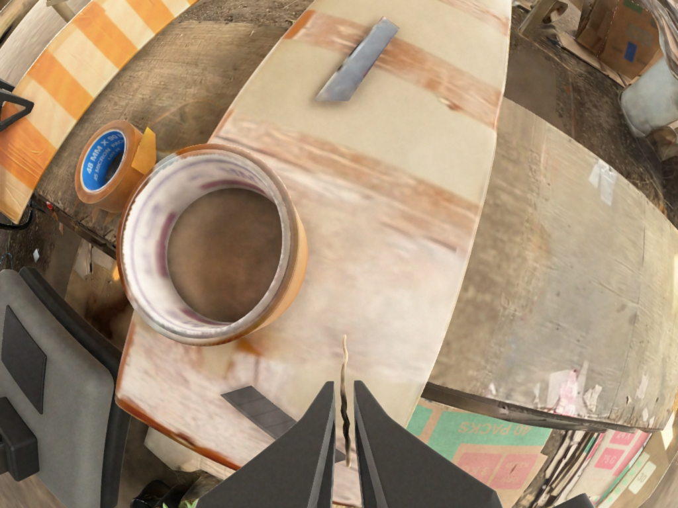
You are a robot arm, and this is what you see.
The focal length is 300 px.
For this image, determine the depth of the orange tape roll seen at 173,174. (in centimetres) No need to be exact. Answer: Estimated at 12 cm.
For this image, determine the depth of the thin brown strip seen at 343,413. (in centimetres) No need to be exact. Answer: Estimated at 10 cm.
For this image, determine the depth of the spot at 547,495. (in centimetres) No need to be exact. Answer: Estimated at 45 cm.
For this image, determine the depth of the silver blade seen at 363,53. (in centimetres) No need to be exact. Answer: Estimated at 17 cm.
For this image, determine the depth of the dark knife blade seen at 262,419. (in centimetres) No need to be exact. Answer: Estimated at 14 cm.
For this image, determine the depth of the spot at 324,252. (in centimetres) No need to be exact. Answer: Estimated at 15 cm.
